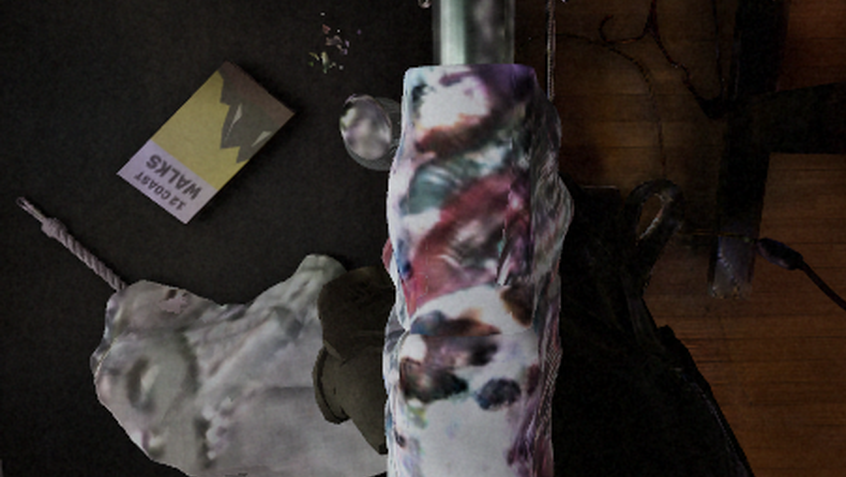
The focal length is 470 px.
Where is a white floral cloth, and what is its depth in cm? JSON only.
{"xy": [479, 419], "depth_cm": 12.5}
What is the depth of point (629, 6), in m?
0.938
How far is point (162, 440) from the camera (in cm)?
48.3
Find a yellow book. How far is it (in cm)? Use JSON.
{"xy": [184, 183], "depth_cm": 51.3}
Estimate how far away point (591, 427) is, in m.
0.406
